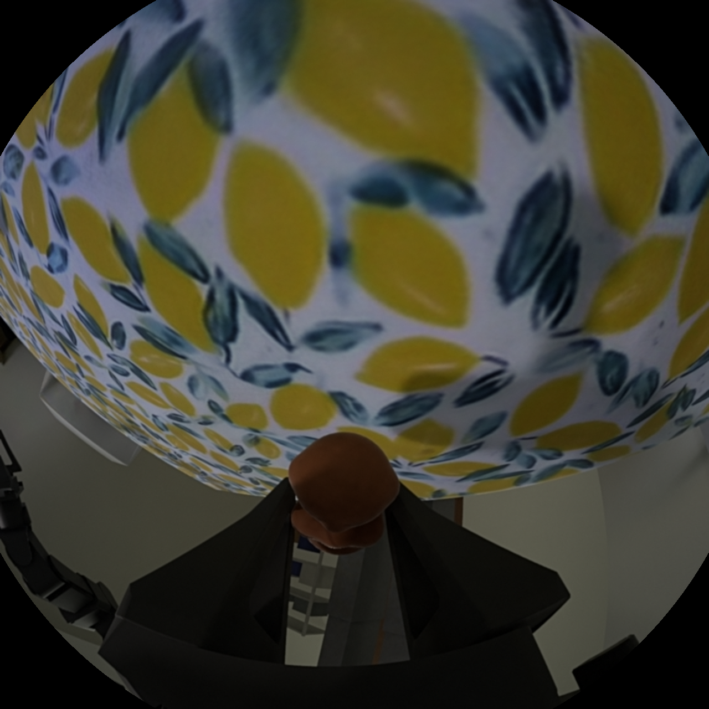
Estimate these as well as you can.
(1) From this vantage point, how far off is the small brown figurine near [330, 474]? Report lengths in centimetres. Digits only.
Solution: 6.7
(2) For the log: distance between the small brown figurine near [330, 474] and the spot at pixel [289, 528]? Report lengths in centimetres. Digits only.
Solution: 3.9
(3) Work out how far the spot at pixel [344, 498] is from the spot at pixel [377, 556]. Report lengths in centimetres. Digits only.
Solution: 36.1
(4) Is the distance from the camera to the spot at pixel [363, 653] smaller than the distance from the camera to the spot at pixel [411, 514]?
Solution: No.
(5) How distant is the spot at pixel [363, 653] from the spot at pixel [350, 477]? Report lengths in centimetres. Digits only.
Solution: 41.1
(6) Given the spot at pixel [289, 528] and the spot at pixel [377, 556], return the one farther from the camera.
Solution: spot at pixel [377, 556]
(7) For this image, is the spot at pixel [350, 477] less than 4 cm away from the camera?
Solution: No.
(8) Depth of the spot at pixel [344, 498] from the viewer? Report lengths in centimetres. Digits only.
Solution: 6.5
